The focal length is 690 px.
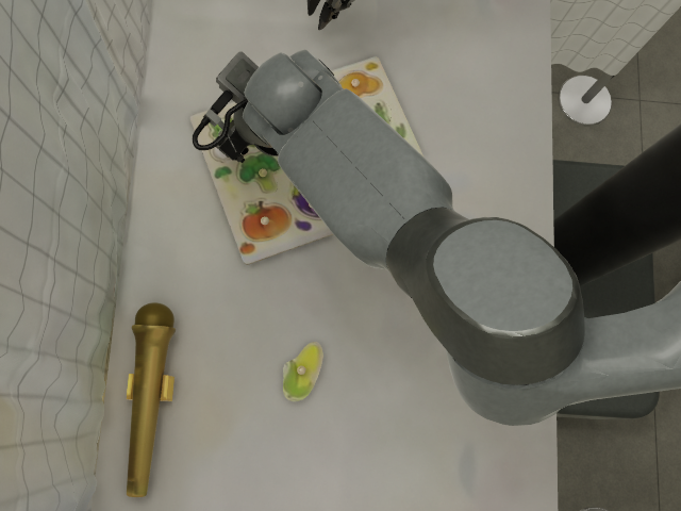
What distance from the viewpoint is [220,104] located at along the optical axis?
738mm

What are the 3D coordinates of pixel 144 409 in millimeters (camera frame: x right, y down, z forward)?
(-246, 192, 868)

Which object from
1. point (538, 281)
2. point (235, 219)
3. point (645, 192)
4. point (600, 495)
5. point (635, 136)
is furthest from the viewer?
point (635, 136)

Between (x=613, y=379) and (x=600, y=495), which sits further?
(x=600, y=495)

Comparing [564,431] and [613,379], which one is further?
[564,431]

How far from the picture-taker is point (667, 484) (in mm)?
1675

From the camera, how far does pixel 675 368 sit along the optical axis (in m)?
0.43

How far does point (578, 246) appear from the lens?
1.11 metres

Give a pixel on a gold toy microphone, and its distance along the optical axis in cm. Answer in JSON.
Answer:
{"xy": [145, 390], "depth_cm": 87.1}

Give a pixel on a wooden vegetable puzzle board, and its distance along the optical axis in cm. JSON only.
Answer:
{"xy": [306, 231], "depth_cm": 97.4}

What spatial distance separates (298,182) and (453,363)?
22.7 cm

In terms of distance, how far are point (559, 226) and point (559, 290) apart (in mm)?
794

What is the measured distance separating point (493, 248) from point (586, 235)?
2.245 feet

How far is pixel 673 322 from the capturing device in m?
0.44

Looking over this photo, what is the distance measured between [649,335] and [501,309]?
0.10m

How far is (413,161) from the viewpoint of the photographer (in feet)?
1.79

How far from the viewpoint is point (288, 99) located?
26.12 inches

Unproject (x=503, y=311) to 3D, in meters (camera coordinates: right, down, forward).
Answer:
(0.098, 0.033, 0.416)

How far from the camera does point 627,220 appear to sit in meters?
0.95
